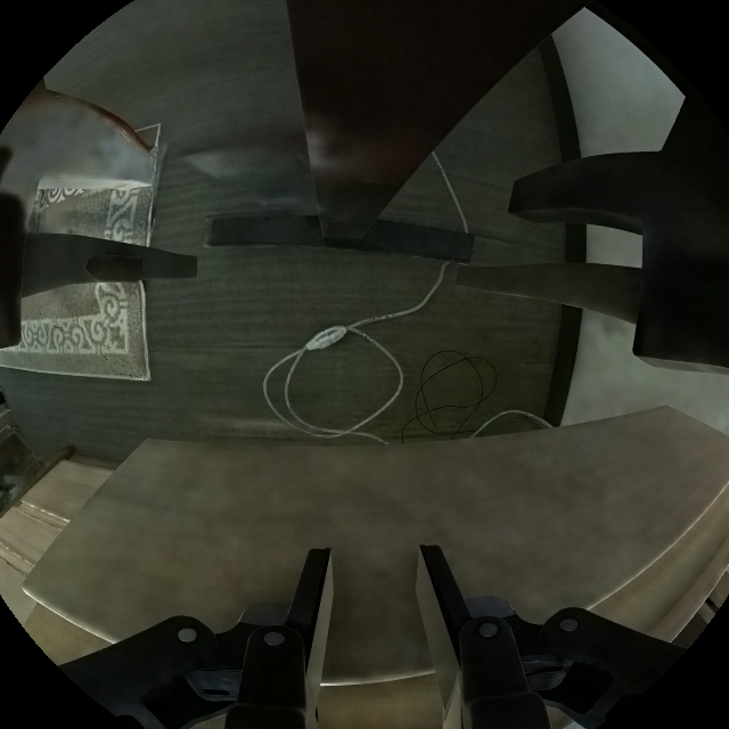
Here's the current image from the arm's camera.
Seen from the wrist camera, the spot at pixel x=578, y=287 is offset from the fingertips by 0.085 m to the right.
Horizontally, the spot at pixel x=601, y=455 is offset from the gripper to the right.
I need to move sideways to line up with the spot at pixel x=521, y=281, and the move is 0.079 m to the right.
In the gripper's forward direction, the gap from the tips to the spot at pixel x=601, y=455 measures 0.092 m.
